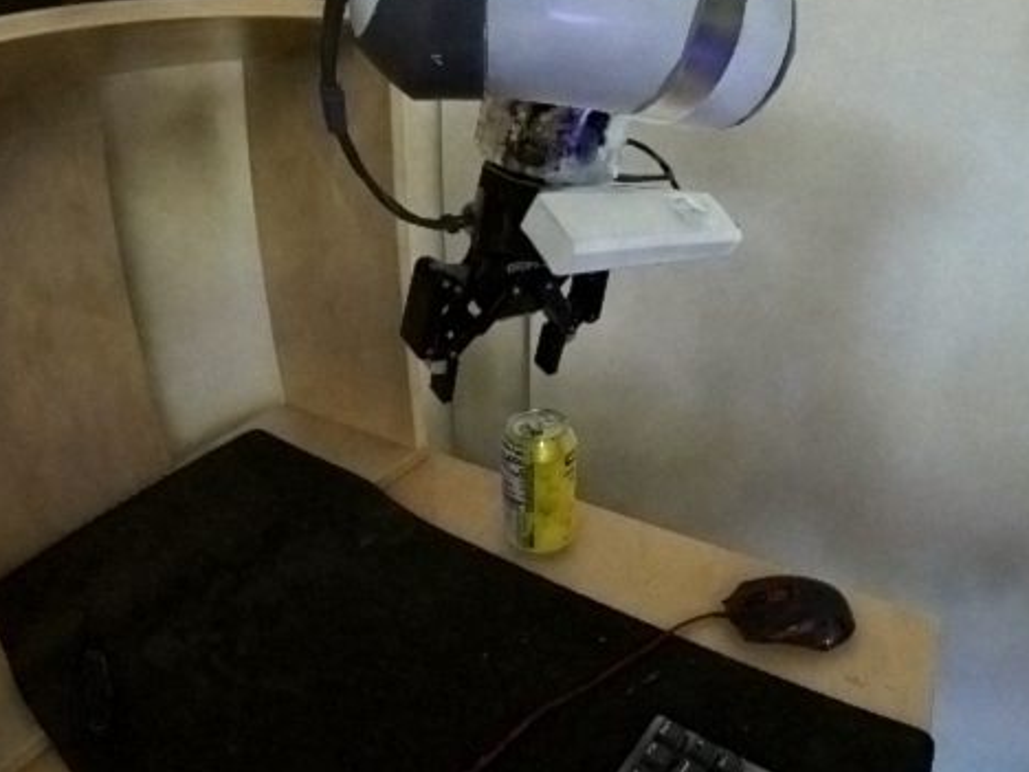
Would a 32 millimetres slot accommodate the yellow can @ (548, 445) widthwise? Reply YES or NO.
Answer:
NO
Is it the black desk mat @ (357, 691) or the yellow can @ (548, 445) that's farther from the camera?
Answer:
I'd go with the yellow can.
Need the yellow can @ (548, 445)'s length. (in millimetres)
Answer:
That's around 129 millimetres.
